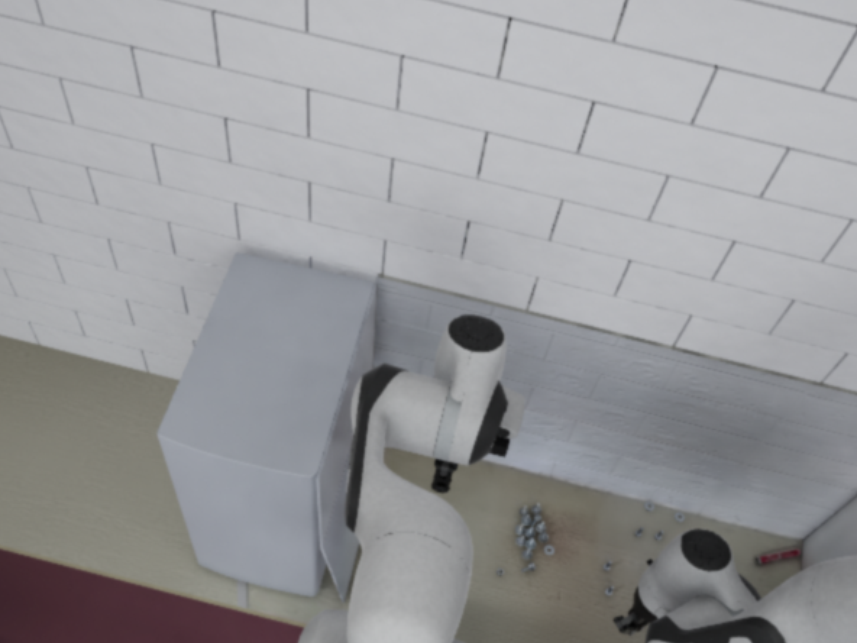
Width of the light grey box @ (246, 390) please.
22.3 centimeters
